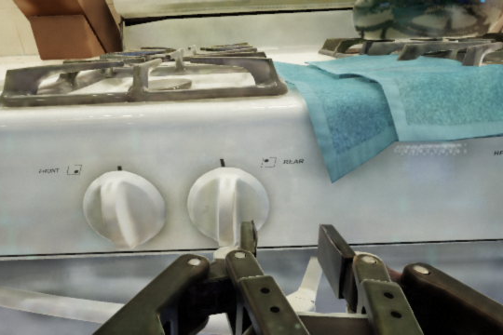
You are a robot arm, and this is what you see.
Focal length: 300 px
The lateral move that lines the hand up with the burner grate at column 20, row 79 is 221mm left.
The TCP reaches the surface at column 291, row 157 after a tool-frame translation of 12mm right, 36mm up and 60mm forward.
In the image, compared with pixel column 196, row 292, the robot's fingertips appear higher.
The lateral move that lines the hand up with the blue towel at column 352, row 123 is 50mm right.
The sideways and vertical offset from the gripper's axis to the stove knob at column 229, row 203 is 32mm left and 12mm up.
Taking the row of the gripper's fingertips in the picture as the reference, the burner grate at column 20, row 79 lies above it.
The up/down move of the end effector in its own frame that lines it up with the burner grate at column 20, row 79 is 96mm up.
